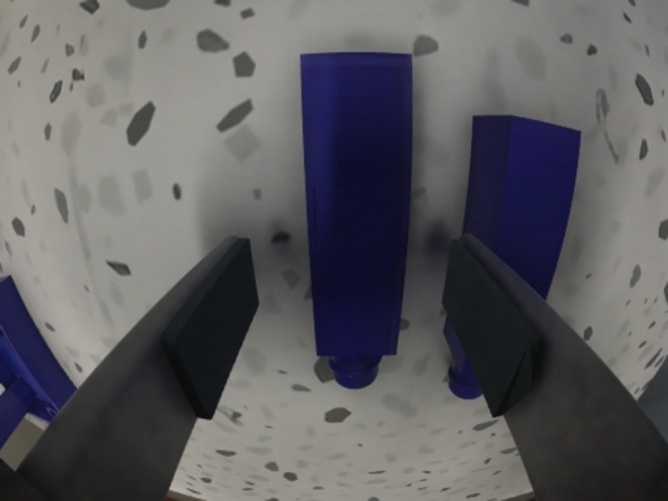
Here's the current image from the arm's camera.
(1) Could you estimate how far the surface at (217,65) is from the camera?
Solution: 94 millimeters
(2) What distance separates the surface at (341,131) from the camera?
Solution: 76 millimeters
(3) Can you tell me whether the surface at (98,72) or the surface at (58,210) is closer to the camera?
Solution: The surface at (98,72)
